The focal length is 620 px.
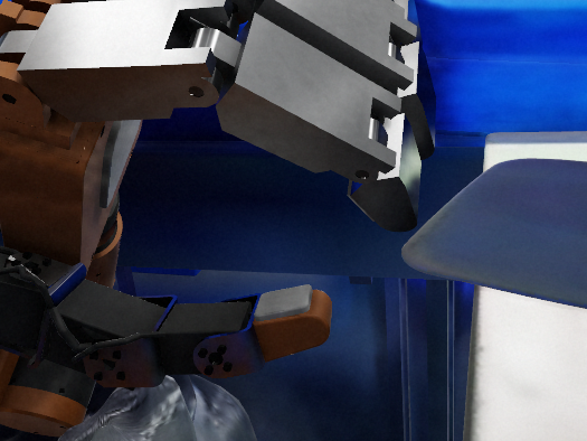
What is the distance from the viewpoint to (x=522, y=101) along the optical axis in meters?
0.395

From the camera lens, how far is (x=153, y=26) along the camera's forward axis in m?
0.195

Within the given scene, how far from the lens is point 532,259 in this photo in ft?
0.740

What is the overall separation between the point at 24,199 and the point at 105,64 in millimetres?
91

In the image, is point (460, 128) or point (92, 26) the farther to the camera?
point (460, 128)

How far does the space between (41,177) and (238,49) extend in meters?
0.095

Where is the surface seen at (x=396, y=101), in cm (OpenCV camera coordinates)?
(3.7, -4.3, 22.2)

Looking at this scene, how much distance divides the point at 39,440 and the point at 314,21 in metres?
0.449

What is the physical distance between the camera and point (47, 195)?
0.248 metres

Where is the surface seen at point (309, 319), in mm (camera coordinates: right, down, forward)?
(7, 41, 259)

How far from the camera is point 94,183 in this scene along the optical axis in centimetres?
26.4

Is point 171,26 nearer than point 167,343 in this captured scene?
Yes

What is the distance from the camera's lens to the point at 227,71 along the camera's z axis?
19.6cm

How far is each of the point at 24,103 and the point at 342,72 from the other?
0.358 feet

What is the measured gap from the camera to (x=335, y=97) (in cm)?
20.6

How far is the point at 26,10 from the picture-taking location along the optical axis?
21.6cm

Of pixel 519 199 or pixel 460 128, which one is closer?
pixel 519 199
